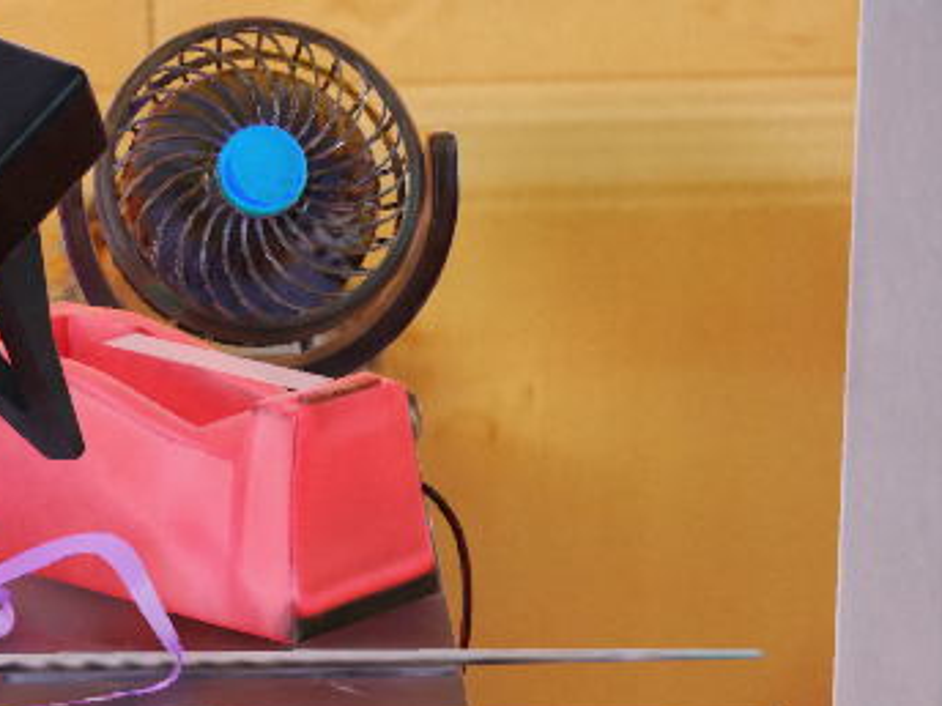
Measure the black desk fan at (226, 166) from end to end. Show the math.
Real size ~ 12.1 cm
Edge pixels: (107, 106), (440, 273)
Apparent size = sqrt((440 - 107)**2 + (273 - 106)**2) = 373 px
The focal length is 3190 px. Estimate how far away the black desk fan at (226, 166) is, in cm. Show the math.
Depth = focal length * real size / apparent size = 3190 * 12.1 / 373 = 103.5 cm
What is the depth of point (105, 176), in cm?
102.6
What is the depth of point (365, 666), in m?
0.852
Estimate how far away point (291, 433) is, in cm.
86.5
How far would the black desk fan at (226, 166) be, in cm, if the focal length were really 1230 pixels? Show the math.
Depth = focal length * real size / apparent size = 1230 * 12.1 / 373 = 39.9 cm
